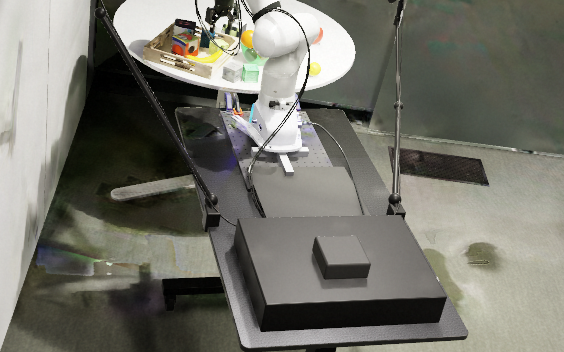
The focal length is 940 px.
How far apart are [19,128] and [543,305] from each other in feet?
7.274

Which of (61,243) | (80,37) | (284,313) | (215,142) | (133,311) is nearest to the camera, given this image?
(284,313)

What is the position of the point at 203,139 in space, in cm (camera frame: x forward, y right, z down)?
(303.9, -25.4, -11.8)

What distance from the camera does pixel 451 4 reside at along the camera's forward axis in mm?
4445

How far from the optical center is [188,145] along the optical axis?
299.6 centimetres

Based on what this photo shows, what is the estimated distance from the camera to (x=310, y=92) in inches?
187.07

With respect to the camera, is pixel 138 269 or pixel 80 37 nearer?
pixel 138 269

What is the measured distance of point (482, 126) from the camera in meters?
4.822

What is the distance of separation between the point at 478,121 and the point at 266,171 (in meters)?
2.188

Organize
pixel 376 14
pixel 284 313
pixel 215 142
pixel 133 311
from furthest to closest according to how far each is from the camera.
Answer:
pixel 376 14 → pixel 133 311 → pixel 215 142 → pixel 284 313

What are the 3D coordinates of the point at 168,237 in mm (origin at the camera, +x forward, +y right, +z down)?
(3874, -467, 253)

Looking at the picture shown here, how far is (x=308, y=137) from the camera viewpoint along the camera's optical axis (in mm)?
3124

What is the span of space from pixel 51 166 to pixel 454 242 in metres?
1.763

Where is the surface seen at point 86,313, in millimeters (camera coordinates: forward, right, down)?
(3433, -712, 501)

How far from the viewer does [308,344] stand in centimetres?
232.2

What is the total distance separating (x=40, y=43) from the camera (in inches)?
125.66

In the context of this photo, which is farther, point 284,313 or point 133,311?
point 133,311

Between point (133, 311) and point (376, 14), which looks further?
point (376, 14)

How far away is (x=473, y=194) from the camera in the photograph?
4.515 m

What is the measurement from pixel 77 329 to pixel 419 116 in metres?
2.188

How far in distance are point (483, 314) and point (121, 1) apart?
2227mm

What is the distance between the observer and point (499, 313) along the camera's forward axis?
381.1 cm

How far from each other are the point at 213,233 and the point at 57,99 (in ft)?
4.529
